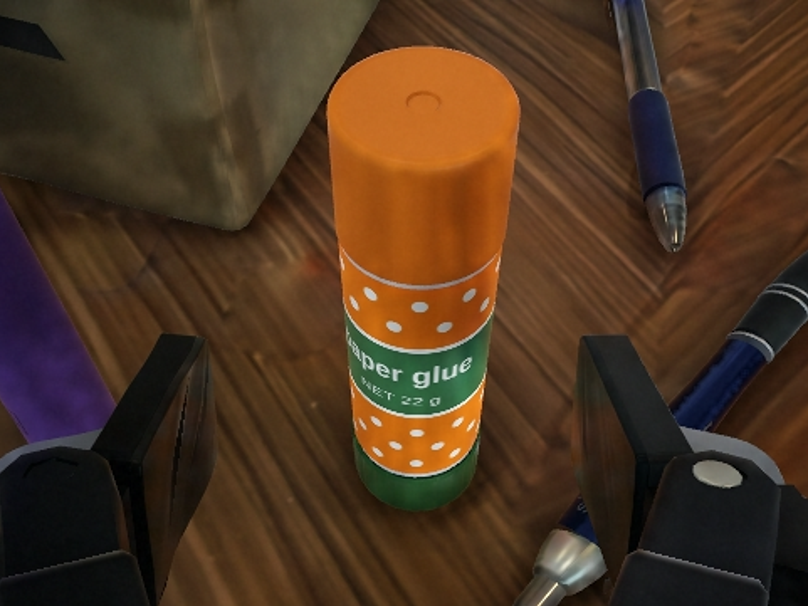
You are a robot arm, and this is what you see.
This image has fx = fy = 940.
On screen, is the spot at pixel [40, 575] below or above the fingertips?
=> The spot at pixel [40, 575] appears below the fingertips in the photo.
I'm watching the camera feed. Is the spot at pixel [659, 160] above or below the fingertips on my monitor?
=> In the camera image, the spot at pixel [659, 160] is above the fingertips.
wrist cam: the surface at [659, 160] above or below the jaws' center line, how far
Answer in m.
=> Jog 0.009 metres up.
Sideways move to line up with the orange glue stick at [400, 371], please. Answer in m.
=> 0.001 metres to the right, more or less.
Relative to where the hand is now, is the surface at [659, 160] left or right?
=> It's right for the surface at [659, 160].
